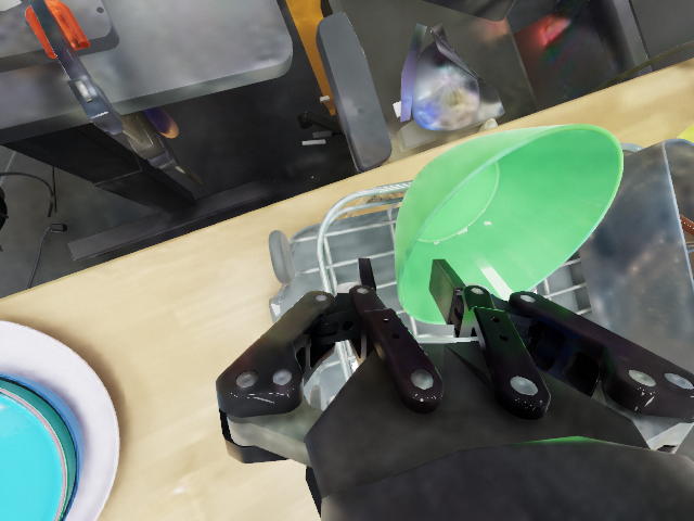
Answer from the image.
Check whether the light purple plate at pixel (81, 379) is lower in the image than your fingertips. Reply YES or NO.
YES
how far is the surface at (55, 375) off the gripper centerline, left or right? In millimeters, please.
301 mm left
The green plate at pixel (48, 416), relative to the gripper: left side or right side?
Left
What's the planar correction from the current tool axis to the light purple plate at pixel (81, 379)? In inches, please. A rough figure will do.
11 in left / 5 in down
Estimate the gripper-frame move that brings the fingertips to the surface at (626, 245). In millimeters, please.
244 mm right / 23 mm down / 106 mm forward
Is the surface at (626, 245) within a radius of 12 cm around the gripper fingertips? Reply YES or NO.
NO
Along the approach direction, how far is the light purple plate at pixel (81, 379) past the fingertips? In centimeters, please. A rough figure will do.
5 cm
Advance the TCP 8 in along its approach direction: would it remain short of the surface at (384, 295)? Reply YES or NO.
NO
